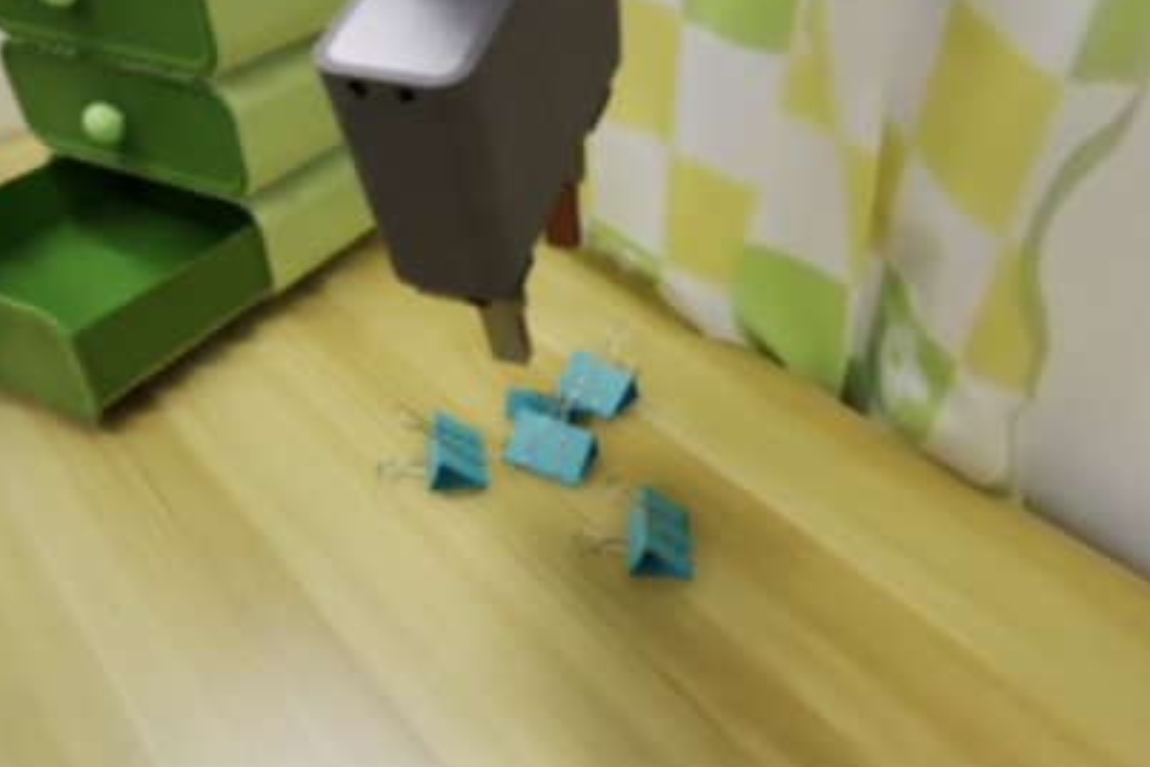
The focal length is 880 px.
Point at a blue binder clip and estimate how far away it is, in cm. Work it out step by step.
Pixel: (610, 382)
Opposite edges: (575, 350), (634, 385)
Apparent size = √((634 - 575)² + (385 - 350)²) = 69 px
Physical size ≈ 4.2 cm
Depth = focal length × physical size / apparent size = 880 × 4.2 / 69 = 53.6 cm
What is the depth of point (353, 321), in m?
0.59
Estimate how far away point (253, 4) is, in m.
0.49
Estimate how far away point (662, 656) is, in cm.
39.5
